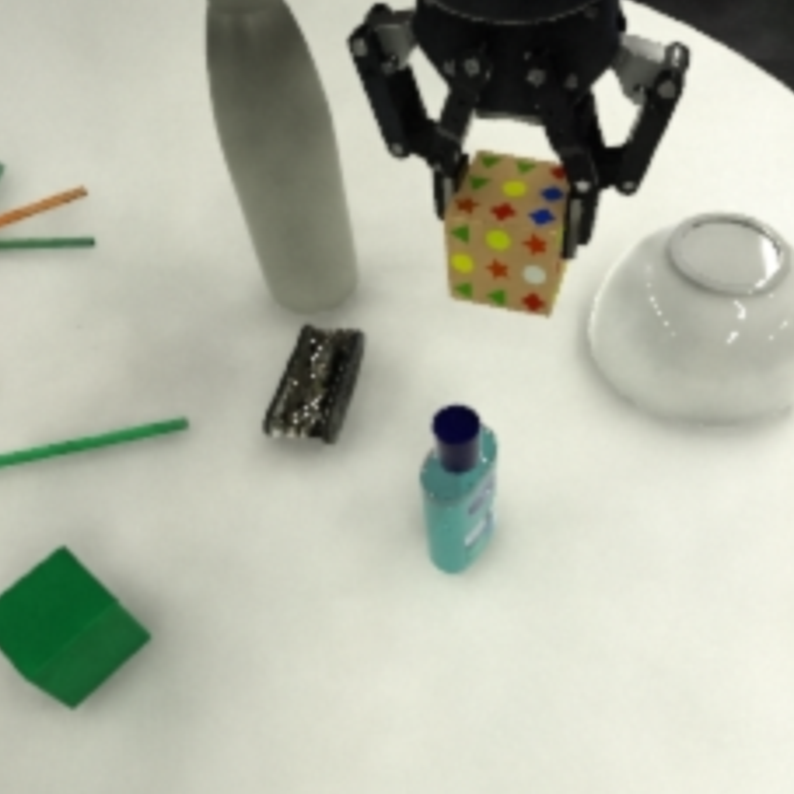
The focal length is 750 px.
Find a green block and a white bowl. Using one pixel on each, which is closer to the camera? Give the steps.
Green block: pixel (36, 617), depth ≈ 36.2 cm
White bowl: pixel (739, 334), depth ≈ 44.3 cm
Comparison: 36.2 < 44.3
Closer to the camera: green block
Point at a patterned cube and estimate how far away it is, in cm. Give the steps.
Position in the image: (501, 246)
Edges: (495, 306), (520, 157)
Size in pixels = √((520 - 495)² + (306 - 157)²) = 151 px
Real size ≈ 7.3 cm
Distance = focal length × real size / size in pixels = 750 × 7.3 / 151 = 36.3 cm
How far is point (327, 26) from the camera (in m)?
0.809
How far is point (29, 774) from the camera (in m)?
0.366
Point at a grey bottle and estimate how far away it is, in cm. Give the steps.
Position in the image: (250, 113)
Edges: (224, 157), (335, 129)
Size in pixels = √((335 - 224)² + (157 - 129)²) = 114 px
Real size ≈ 6.8 cm
Distance = focal length × real size / size in pixels = 750 × 6.8 / 114 = 44.7 cm
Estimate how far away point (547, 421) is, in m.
0.488
